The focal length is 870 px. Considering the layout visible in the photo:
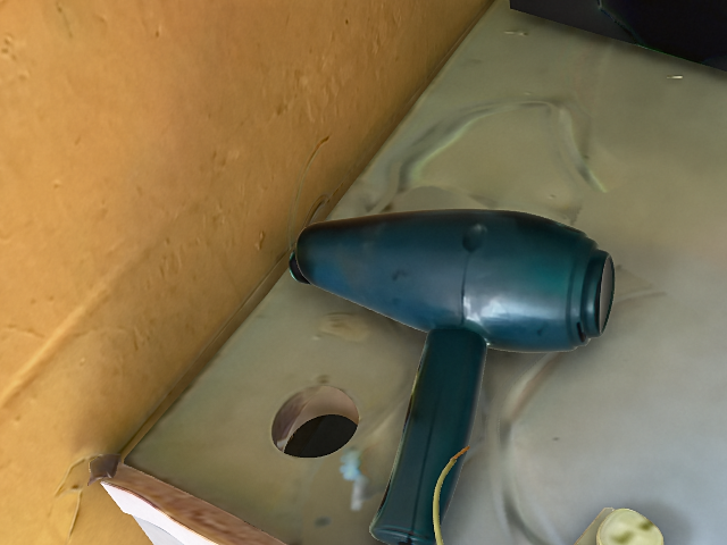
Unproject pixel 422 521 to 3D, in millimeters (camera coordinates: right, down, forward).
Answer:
(34, 143, 502)

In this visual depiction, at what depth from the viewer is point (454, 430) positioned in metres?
0.54

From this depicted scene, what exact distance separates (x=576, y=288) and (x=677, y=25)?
1.135ft

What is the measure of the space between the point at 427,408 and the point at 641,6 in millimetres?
447

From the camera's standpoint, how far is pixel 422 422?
546mm

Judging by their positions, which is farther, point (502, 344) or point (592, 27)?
point (592, 27)

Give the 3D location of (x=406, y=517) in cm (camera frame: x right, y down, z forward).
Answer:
(2.5, 14.1, 50.5)

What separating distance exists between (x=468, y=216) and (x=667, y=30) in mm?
329

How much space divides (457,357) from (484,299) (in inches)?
1.65

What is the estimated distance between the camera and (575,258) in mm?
553

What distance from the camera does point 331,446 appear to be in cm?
78.5

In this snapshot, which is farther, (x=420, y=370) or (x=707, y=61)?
(x=707, y=61)

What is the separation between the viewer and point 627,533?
0.48 m

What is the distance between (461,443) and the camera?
538mm

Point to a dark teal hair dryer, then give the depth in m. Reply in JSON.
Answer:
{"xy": [508, 278], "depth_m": 0.554}

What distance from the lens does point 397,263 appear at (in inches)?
23.11

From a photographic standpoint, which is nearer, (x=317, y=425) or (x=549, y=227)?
(x=549, y=227)

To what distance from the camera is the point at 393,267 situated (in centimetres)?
58.8
